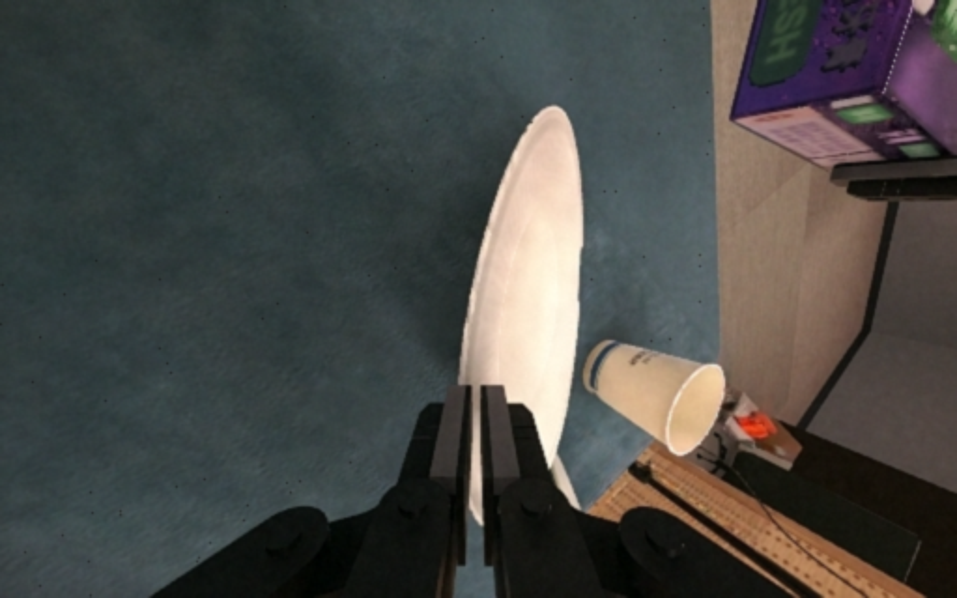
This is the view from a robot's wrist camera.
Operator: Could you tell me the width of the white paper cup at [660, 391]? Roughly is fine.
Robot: 6 cm
